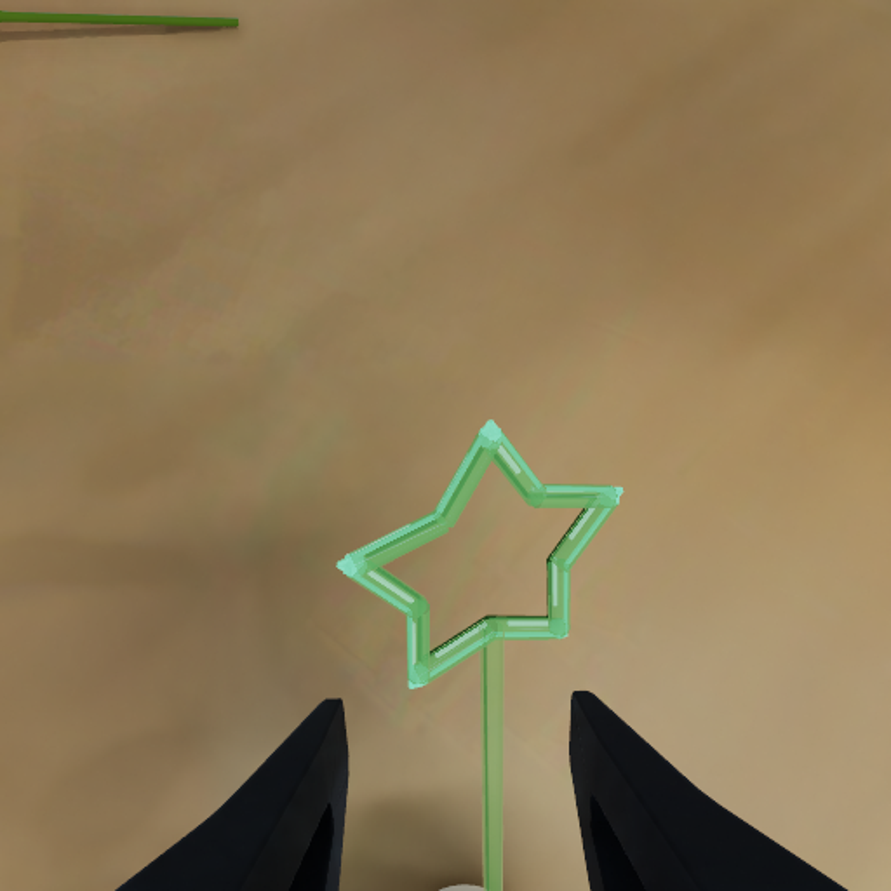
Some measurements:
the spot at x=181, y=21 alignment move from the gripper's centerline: 13.1cm to the left; 16.6cm up.
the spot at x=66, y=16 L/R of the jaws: Left.
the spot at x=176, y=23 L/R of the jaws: Left.
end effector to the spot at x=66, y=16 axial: 27.8cm.
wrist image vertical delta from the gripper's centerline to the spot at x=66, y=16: 16.4cm up.
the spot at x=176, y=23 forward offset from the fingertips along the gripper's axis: 29.6cm.
